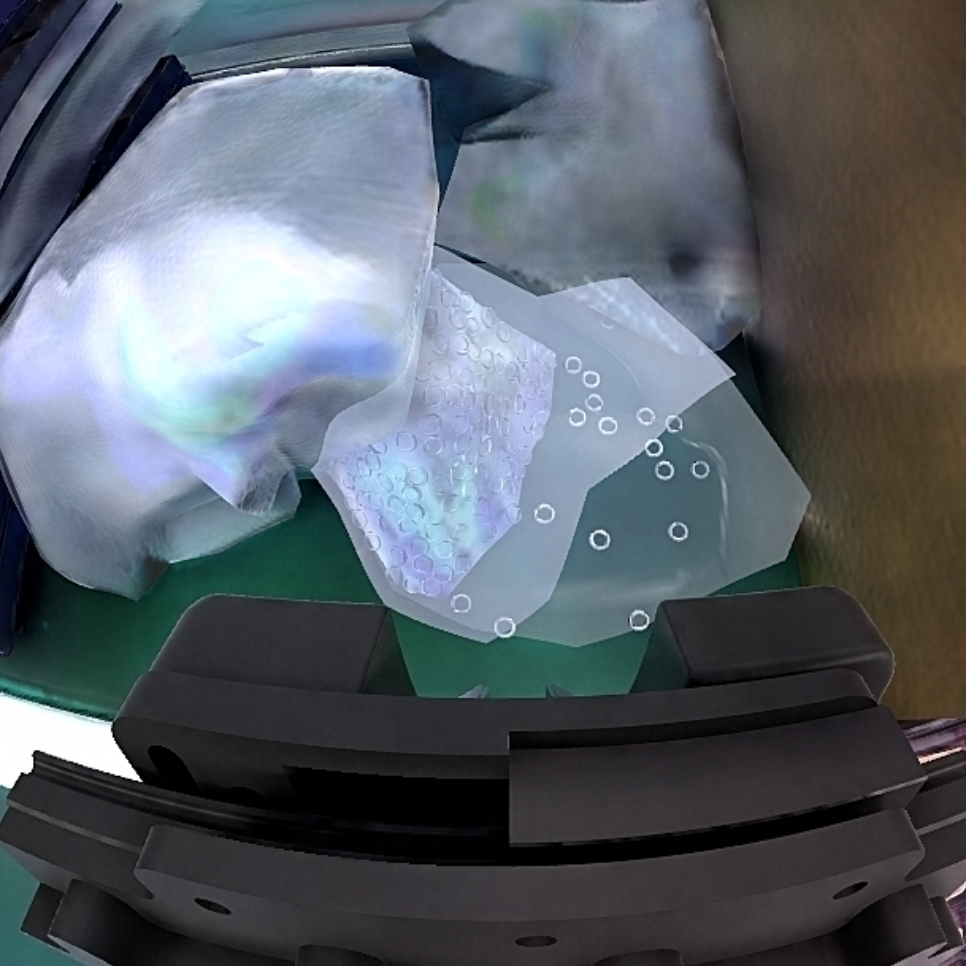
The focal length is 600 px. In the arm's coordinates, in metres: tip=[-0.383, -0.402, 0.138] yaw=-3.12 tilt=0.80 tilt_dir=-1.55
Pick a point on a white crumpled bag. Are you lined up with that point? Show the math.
White crumpled bag: at (115, 395)
Spot straight below the gripper: (516, 686)
Error right in the picture ~ -0.112 m
Error up in the picture ~ 0.073 m
Picture right, in the arm's axes = (cos(yaw), sin(yaw)) = (cos(-3.12), sin(-3.12)) = (-1.000, -0.022)
Picture up, in the arm's axes = (-sin(yaw), cos(yaw)) = (0.022, -1.000)
Move = error right * picture right + error up * picture up = -0.112 * (-1.000, -0.022) + 0.073 * (0.022, -1.000) = (0.114, -0.071) m
New position = tip + move = (-0.383, -0.402) + (0.114, -0.071) = (-0.269, -0.473) m
Distance to move = sqrt(0.114**2 + (-0.071)**2) = 0.134 m
Lined up (within 0.02 m)? 0.134 >= 0.02, so no
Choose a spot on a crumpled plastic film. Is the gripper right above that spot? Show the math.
Crumpled plastic film: at (546, 94)
Spot straight below the gripper: (516, 686)
Error right in the picture ~ 0.018 m
Error up in the picture ~ 0.256 m
Picture right, in the arm's axes = (cos(yaw), sin(yaw)) = (cos(-3.12), sin(-3.12)) = (-1.000, -0.022)
Picture up, in the arm's axes = (-sin(yaw), cos(yaw)) = (0.022, -1.000)
Move = error right * picture right + error up * picture up = 0.018 * (-1.000, -0.022) + 0.256 * (0.022, -1.000) = (-0.012, -0.256) m
New position = tip + move = (-0.383, -0.402) + (-0.012, -0.256) = (-0.395, -0.658) m
Distance to move = sqrt((-0.012)**2 + (-0.256)**2) = 0.256 m
Lined up (within 0.02 m)? 0.256 >= 0.02, so no
